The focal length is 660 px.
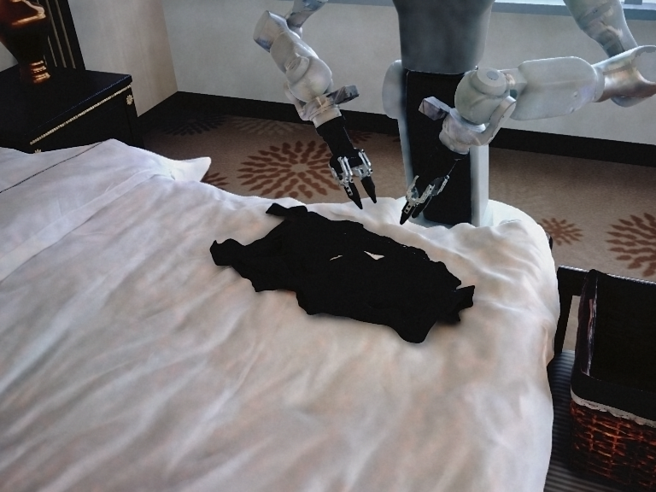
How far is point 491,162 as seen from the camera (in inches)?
116.58

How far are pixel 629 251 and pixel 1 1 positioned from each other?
7.712 feet

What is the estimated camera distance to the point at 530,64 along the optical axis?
3.892ft

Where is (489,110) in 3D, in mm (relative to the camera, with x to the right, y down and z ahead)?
(283, -238, 1151)

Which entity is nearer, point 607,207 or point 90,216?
point 90,216

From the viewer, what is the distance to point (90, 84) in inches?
92.37

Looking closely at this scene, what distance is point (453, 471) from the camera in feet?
2.875

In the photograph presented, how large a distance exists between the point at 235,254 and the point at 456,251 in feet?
1.484

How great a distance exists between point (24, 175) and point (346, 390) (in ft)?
3.262

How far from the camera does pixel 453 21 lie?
1.396 metres

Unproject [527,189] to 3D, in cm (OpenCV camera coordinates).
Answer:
(83.7, -23.8, 274.9)

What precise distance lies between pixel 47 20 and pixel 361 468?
6.643 ft

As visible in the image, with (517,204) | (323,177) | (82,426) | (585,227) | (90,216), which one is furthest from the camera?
(323,177)

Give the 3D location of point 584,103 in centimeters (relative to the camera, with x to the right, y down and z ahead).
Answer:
(49.0, -27.1, 125.0)

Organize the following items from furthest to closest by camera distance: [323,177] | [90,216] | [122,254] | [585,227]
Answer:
[323,177] → [585,227] → [90,216] → [122,254]

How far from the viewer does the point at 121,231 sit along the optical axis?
1.456 m

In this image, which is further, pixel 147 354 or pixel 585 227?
pixel 585 227

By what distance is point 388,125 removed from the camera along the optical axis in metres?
3.236

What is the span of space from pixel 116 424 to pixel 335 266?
47.8 centimetres

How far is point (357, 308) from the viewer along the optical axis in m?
1.167

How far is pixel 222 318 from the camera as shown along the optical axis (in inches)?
47.44

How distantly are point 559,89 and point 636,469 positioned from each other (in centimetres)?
65.9

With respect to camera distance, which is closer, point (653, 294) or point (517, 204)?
point (653, 294)
